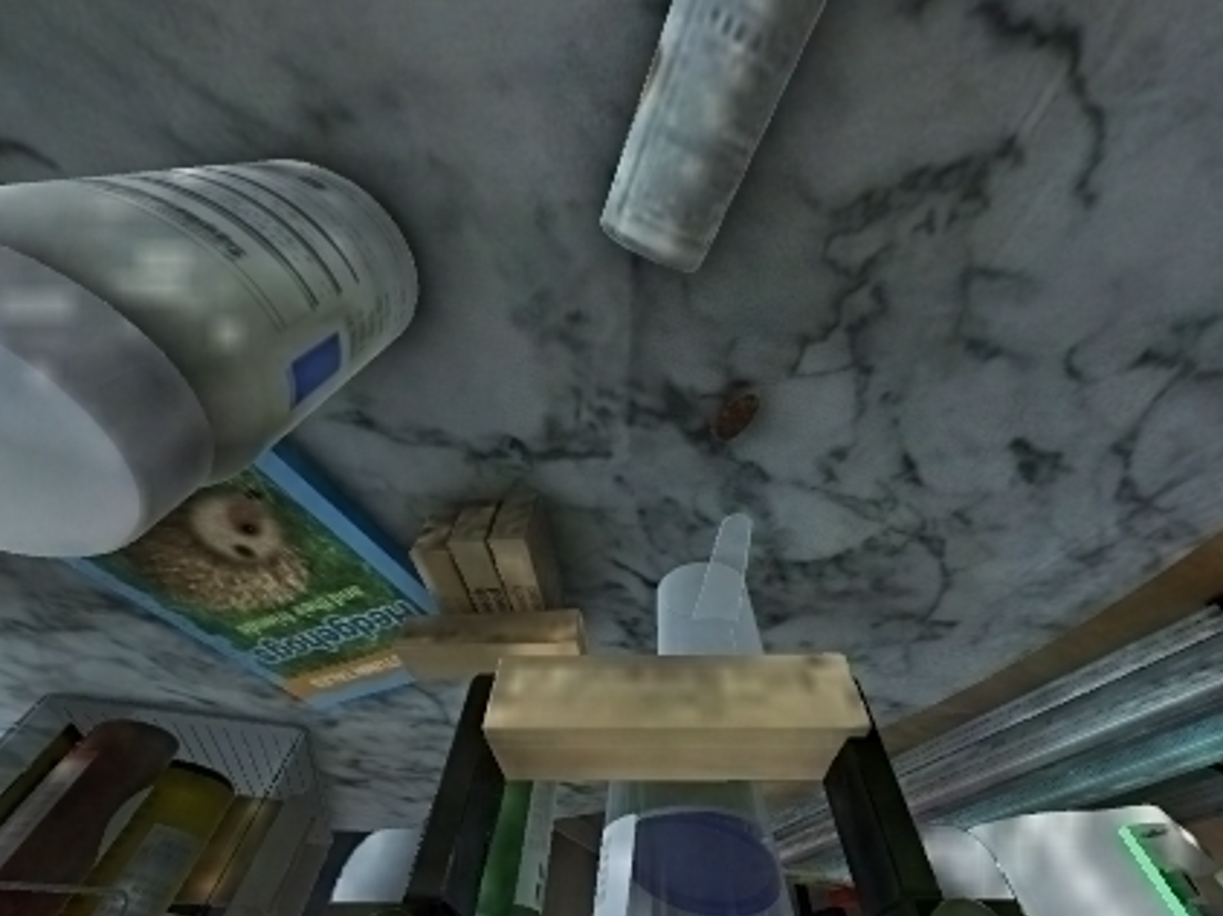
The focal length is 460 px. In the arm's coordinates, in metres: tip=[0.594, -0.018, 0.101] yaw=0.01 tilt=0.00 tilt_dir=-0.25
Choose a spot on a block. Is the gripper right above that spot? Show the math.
Block: pixel (476, 575)
Where the gripper would land: (653, 463)
Offset right in the picture ~ -0.070 m
Offset up in the picture ~ -0.035 m
Picture right, in the arm's axes = (cos(yaw), sin(yaw)) = (cos(0.01), sin(0.01)) = (1.000, 0.010)
Picture up, in the arm's axes = (-sin(yaw), cos(yaw)) = (-0.010, 1.000)
Move = offset right * picture right + offset up * picture up = -0.070 * (1.000, 0.010) + (-0.035) * (-0.010, 1.000) = (-0.070, -0.036) m
Goal = tip + move = (0.594, -0.018) + (-0.070, -0.036) = (0.524, -0.054) m
Distance to move = sqrt((-0.070)**2 + (-0.036)**2) = 0.079 m
Lined up (within 0.02 m)? 0.079 >= 0.02, so no
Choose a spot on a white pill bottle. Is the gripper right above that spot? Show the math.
White pill bottle: pixel (308, 288)
Where the gripper would land: (653, 463)
Offset right in the picture ~ -0.072 m
Offset up in the picture ~ 0.082 m
Picture right, in the arm's axes = (cos(yaw), sin(yaw)) = (cos(0.01), sin(0.01)) = (1.000, 0.010)
Picture up, in the arm's axes = (-sin(yaw), cos(yaw)) = (-0.010, 1.000)
Move = offset right * picture right + offset up * picture up = -0.072 * (1.000, 0.010) + 0.082 * (-0.010, 1.000) = (-0.073, 0.081) m
Goal = tip + move = (0.594, -0.018) + (-0.073, 0.081) = (0.521, 0.063) m
Distance to move = sqrt((-0.073)**2 + 0.081**2) = 0.109 m
Lined up (within 0.02 m)? 0.109 >= 0.02, so no
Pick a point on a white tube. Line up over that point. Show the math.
White tube: pixel (688, 123)
Where the gripper would land: (653, 463)
Offset right in the picture ~ 0.004 m
Offset up in the picture ~ 0.109 m
Picture right, in the arm's axes = (cos(yaw), sin(yaw)) = (cos(0.01), sin(0.01)) = (1.000, 0.010)
Picture up, in the arm's axes = (-sin(yaw), cos(yaw)) = (-0.010, 1.000)
Move = offset right * picture right + offset up * picture up = 0.004 * (1.000, 0.010) + 0.109 * (-0.010, 1.000) = (0.003, 0.109) m
Goal = tip + move = (0.594, -0.018) + (0.003, 0.109) = (0.597, 0.091) m
Distance to move = sqrt(0.003**2 + 0.109**2) = 0.109 m
Lined up before moving (within 0.02 m)? 0.109 >= 0.02, so no
